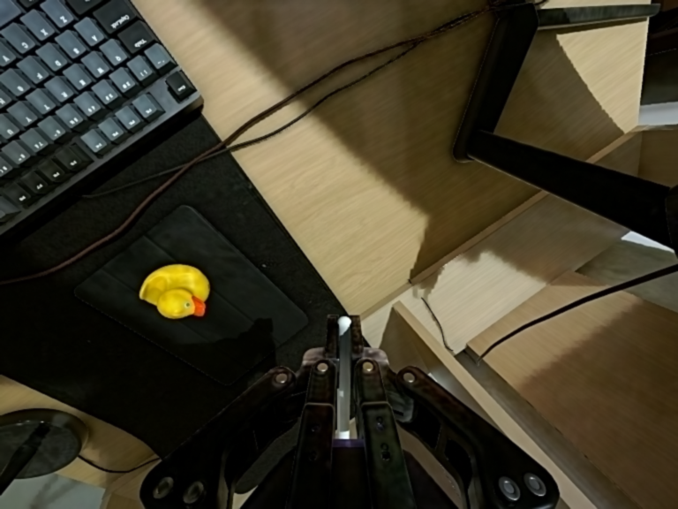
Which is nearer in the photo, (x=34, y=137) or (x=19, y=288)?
(x=34, y=137)

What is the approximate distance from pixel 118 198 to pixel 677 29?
160.2 centimetres

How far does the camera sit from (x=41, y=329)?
0.32 metres

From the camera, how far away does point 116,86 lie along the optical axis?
0.24 metres

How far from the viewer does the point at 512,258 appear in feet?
1.68

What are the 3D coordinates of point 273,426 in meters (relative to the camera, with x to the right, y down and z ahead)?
(-0.030, 0.079, 0.115)

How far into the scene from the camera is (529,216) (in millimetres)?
482

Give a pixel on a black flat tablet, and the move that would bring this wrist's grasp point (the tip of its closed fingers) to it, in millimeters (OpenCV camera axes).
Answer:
(250, 300), offset (-135, 22, 209)

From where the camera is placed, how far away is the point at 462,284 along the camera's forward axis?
0.50 meters

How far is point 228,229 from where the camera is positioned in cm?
33.8

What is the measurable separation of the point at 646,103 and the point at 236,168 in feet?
5.30

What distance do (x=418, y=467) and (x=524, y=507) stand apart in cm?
2.9

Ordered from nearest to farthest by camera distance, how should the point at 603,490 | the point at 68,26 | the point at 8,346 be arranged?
1. the point at 68,26
2. the point at 8,346
3. the point at 603,490

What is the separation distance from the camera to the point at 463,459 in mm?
100

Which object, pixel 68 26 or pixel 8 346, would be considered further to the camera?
pixel 8 346

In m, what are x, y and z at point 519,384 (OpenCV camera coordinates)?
(0.339, 0.244, 0.469)

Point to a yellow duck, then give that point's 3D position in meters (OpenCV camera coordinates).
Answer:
[173, 293], at (-0.187, 0.044, 0.282)

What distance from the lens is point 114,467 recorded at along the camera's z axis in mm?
436

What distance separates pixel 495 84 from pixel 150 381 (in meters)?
0.67
